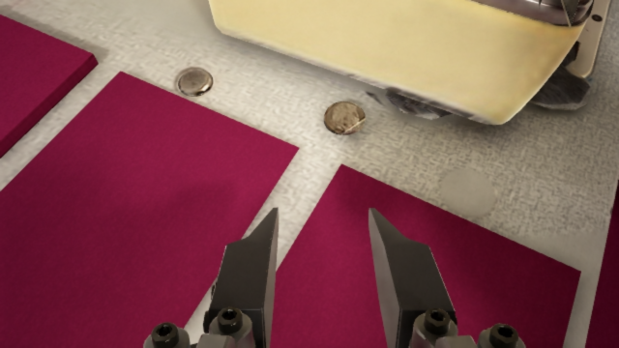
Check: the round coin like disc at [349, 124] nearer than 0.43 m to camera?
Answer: Yes
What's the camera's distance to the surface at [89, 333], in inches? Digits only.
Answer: 7.5
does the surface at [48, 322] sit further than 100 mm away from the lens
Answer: Yes
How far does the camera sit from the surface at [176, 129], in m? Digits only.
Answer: 0.246
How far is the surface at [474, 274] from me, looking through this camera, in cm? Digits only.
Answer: 20.4
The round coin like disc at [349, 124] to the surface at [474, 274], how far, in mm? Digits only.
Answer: 98
